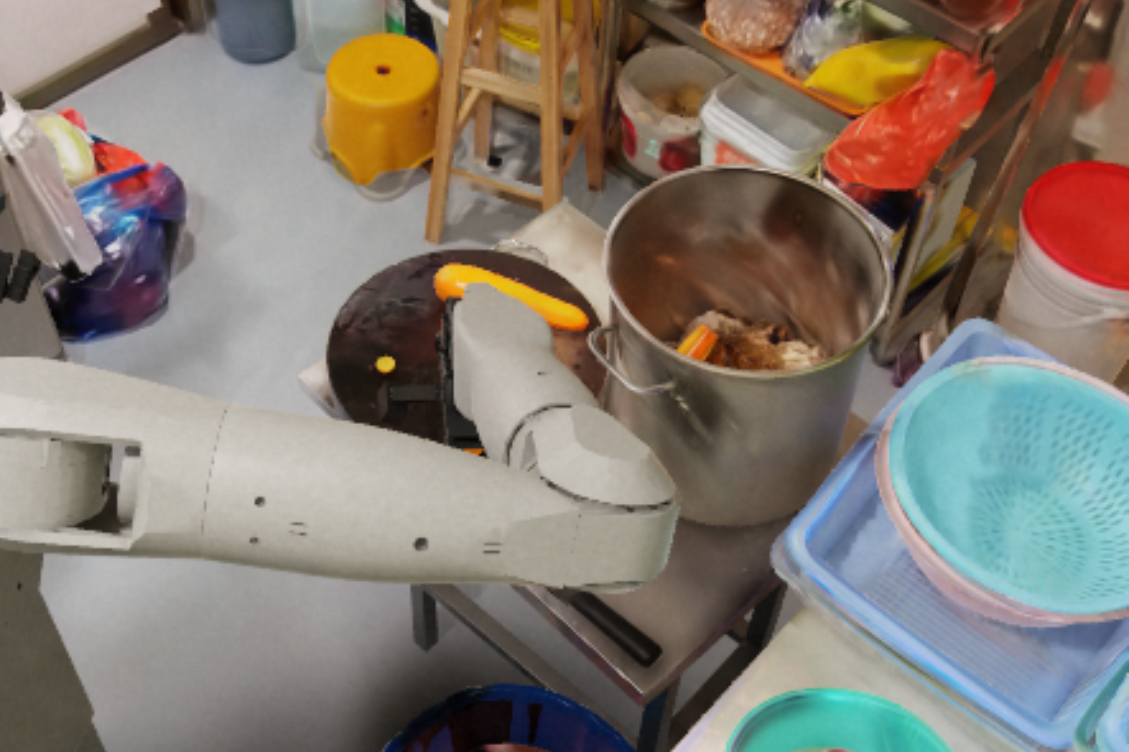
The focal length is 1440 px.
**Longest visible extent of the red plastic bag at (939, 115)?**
From one end to the other, the red plastic bag at (939, 115) is roughly 0.9 ft.

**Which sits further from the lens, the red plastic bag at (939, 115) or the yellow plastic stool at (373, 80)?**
Comparing the red plastic bag at (939, 115) and the yellow plastic stool at (373, 80), the more distant object is the yellow plastic stool.

